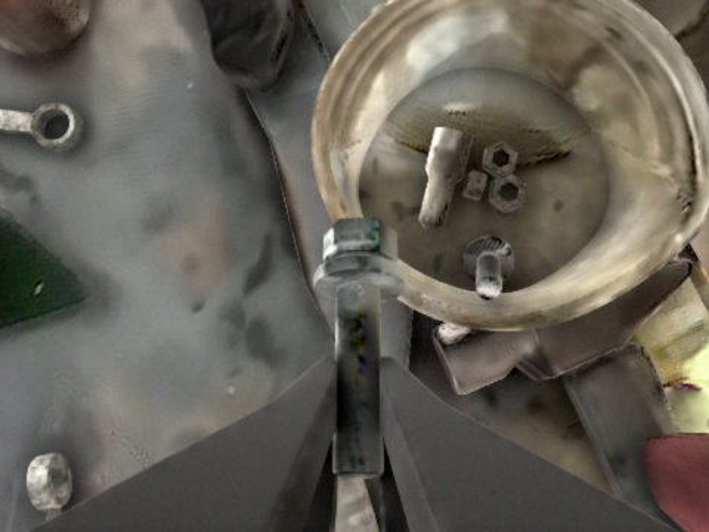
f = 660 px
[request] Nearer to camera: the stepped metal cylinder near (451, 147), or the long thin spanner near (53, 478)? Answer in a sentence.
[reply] Of the stepped metal cylinder near (451, 147) and the long thin spanner near (53, 478), nearest the camera position is the stepped metal cylinder.
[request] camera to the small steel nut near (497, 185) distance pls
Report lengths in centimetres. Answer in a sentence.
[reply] From the viewpoint of this photo, the small steel nut near (497, 185) is 23.1 cm away.
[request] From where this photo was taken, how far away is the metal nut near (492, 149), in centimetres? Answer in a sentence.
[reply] The range from the camera to the metal nut near (492, 149) is 23.2 cm.
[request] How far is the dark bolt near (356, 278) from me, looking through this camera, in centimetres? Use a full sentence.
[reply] The distance between the camera and the dark bolt near (356, 278) comes out to 11.8 cm.
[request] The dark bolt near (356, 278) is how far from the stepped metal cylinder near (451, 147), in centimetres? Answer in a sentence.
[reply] Measured in 3D, the distance from the stepped metal cylinder near (451, 147) to the dark bolt near (356, 278) is 12.0 cm.
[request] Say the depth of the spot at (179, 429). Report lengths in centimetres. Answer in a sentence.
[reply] Looking through the camera, the spot at (179, 429) is about 27.1 cm away.
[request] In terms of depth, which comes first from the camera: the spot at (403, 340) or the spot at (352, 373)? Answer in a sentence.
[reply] The spot at (403, 340) and the spot at (352, 373) differ in depth, and the closer of them is the spot at (352, 373).
